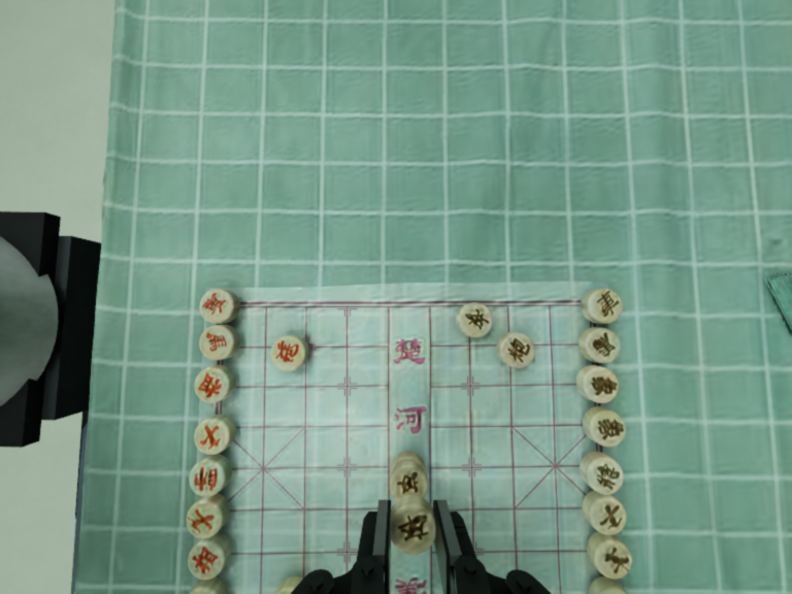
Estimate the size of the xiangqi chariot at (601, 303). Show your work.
True size: about 2.5 cm
Edge pixels: (601, 288), (601, 323)
Size in the image = 323 - 288 = 35 px
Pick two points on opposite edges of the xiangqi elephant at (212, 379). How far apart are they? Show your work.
True size: about 2.4 cm
Edge pixels: (207, 368), (222, 398)
Size in the image = sqrt((222 - 207)^2 + (398 - 368)^2) = 34 px
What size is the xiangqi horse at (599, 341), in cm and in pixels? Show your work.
True size: about 2.4 cm
Edge pixels: (599, 327), (599, 362)
Size in the image = 362 - 327 = 35 px
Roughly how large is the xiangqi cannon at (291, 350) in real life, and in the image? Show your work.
True size: about 2.6 cm
Edge pixels: (276, 366), (303, 339)
Size in the image = sqrt((303 - 276)^2 + (366 - 339)^2) = 38 px
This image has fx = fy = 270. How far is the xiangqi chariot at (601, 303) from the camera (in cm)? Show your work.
Distance from the camera = focal length * true size / size in the image = 270 * 2.5 / 35 = 19.3 cm
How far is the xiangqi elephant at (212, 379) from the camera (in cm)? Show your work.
Distance from the camera = focal length * true size / size in the image = 270 * 2.4 / 34 = 19.1 cm
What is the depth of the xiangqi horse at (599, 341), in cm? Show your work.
Distance from the camera = focal length * true size / size in the image = 270 * 2.4 / 35 = 18.5 cm
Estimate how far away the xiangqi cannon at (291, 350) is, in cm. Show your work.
Distance from the camera = focal length * true size / size in the image = 270 * 2.6 / 38 = 18.5 cm
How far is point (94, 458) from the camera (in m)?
0.20
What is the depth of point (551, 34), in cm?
22.1
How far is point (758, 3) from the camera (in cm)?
22.2
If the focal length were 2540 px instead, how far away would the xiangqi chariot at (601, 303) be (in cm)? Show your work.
Distance from the camera = focal length * true size / size in the image = 2540 * 2.5 / 35 = 181.4 cm
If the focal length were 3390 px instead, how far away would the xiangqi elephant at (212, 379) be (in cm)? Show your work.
Distance from the camera = focal length * true size / size in the image = 3390 * 2.4 / 34 = 239.3 cm
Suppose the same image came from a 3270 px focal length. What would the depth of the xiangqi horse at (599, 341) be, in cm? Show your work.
Distance from the camera = focal length * true size / size in the image = 3270 * 2.4 / 35 = 224.2 cm
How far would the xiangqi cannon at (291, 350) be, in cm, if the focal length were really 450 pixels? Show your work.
Distance from the camera = focal length * true size / size in the image = 450 * 2.6 / 38 = 30.8 cm
